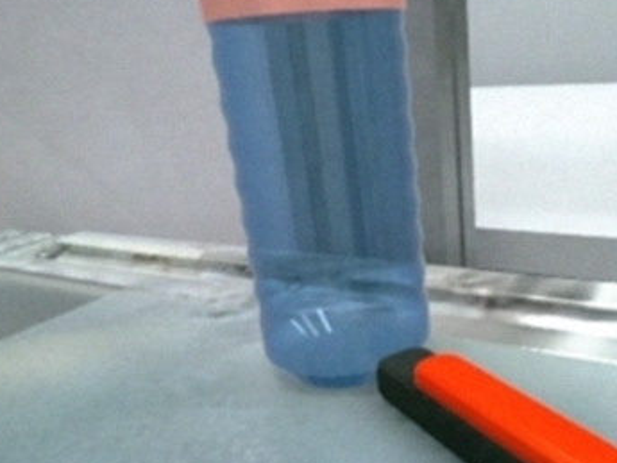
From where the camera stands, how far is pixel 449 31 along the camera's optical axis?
1.005 feet

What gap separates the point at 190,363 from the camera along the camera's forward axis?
243 millimetres

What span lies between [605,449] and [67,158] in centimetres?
44.6

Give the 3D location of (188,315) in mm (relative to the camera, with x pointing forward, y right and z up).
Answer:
(291, -50, -38)

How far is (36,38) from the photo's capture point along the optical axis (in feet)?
1.543

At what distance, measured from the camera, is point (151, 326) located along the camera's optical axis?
28.5 centimetres

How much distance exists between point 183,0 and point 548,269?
27.5cm

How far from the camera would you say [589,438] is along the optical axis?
0.416 feet

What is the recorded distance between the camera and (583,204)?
17.34 inches

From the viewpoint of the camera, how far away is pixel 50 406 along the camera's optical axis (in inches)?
8.96

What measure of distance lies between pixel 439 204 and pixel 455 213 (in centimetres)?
1.5

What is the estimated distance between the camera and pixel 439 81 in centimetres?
29.4

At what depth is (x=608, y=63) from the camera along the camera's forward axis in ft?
4.679

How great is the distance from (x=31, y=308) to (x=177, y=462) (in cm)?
17.8

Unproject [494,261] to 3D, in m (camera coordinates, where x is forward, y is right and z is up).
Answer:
(0.417, 0.131, -0.021)

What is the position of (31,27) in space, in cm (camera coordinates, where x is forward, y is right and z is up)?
(47.0, -17.6, 13.3)
